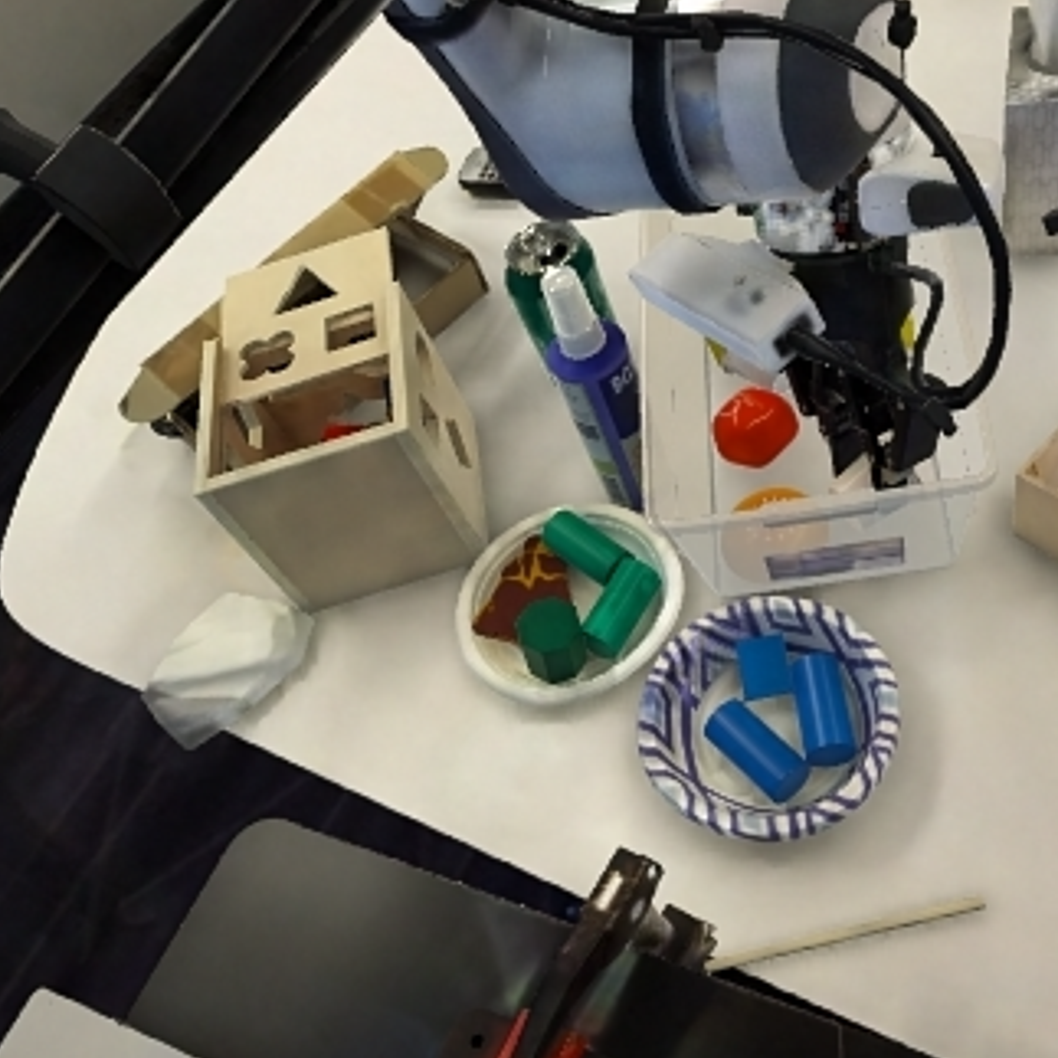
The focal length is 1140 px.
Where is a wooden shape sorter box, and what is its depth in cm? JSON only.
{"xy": [329, 525], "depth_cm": 73.4}
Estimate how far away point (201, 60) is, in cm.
10.3
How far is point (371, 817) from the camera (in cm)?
156.3
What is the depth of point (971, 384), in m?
0.440
